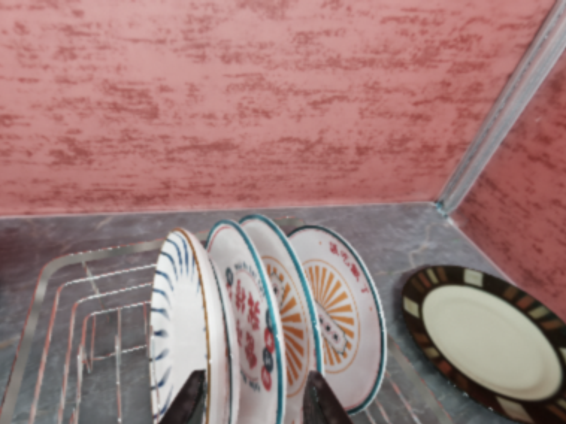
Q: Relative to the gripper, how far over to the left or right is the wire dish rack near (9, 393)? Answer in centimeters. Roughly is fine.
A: Something like 18 centimeters to the left.
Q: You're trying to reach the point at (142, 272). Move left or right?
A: Left, judging by the image.
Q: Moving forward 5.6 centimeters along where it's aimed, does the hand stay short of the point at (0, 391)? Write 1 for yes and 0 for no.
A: 1
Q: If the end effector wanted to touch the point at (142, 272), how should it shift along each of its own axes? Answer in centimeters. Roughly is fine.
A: Shift 18 centimeters to the left, 15 centimeters down and 30 centimeters forward.
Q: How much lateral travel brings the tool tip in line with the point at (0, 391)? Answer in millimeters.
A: About 277 millimeters to the left, I think.
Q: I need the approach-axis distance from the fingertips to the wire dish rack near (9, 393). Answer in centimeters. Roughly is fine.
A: 7 centimeters forward.
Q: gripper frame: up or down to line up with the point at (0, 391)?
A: It's down in the gripper's frame.
